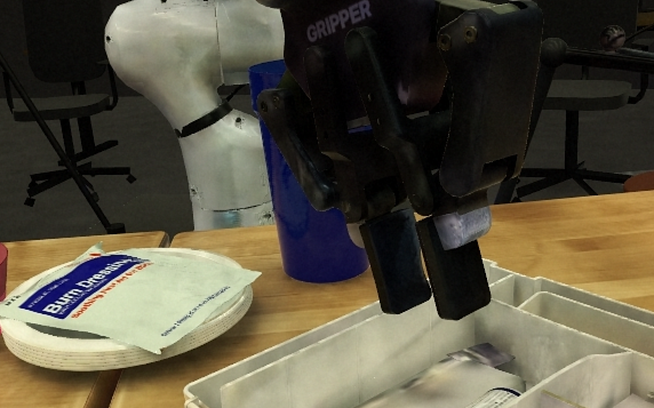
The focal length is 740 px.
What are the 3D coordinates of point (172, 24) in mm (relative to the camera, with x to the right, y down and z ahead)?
(-167, -194, 791)

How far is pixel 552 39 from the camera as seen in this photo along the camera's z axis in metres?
0.91

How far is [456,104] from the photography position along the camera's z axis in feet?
0.74

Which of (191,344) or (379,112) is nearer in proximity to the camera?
(379,112)

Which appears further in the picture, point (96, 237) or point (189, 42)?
point (189, 42)

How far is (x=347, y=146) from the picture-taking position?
0.901 ft

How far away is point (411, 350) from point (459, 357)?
28 millimetres

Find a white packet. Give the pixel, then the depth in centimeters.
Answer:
(126,290), 44.8 centimeters

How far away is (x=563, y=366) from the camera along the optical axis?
14.18 inches

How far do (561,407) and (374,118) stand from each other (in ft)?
0.43

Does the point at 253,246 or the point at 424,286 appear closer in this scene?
the point at 424,286

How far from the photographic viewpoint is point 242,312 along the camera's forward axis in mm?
449

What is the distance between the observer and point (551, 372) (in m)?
0.37

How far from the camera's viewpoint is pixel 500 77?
0.22 meters

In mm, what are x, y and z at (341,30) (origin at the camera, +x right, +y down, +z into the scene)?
(5, -62, 263)

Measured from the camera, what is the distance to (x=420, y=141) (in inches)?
9.83

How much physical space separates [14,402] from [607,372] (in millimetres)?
303

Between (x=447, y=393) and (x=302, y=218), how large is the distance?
19.0 centimetres
